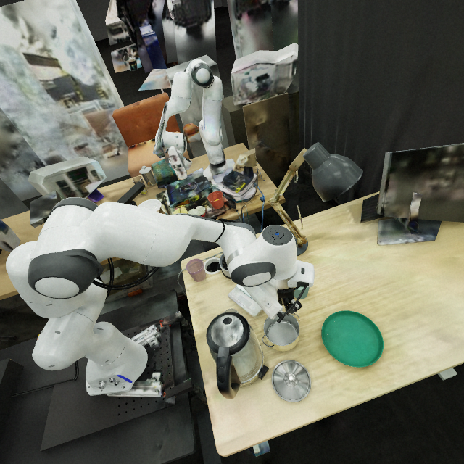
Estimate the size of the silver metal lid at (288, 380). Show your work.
Physical size: about 12.0 cm
Opposite edges: (271, 380), (311, 380)
Apparent size = 311 - 271 = 40 px
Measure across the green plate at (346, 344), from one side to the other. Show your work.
Physical size: about 17.9 cm
Opposite edges: (340, 362), (364, 315)
Apparent size = sqrt((364 - 340)^2 + (362 - 315)^2) = 53 px
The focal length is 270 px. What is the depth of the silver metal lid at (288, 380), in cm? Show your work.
Distance from the camera = focal length * physical size / apparent size = 270 * 12.0 / 40 = 81.0 cm
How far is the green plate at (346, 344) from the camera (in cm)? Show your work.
Distance from the camera = focal length * physical size / apparent size = 270 * 17.9 / 53 = 91.2 cm
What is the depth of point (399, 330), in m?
0.878
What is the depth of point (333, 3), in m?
1.637
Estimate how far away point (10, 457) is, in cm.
90.1
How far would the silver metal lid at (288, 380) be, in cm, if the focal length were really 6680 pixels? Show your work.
Distance from the camera = focal length * physical size / apparent size = 6680 * 12.0 / 40 = 2004.0 cm
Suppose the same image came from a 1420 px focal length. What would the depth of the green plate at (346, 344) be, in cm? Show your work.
Distance from the camera = focal length * physical size / apparent size = 1420 * 17.9 / 53 = 479.6 cm
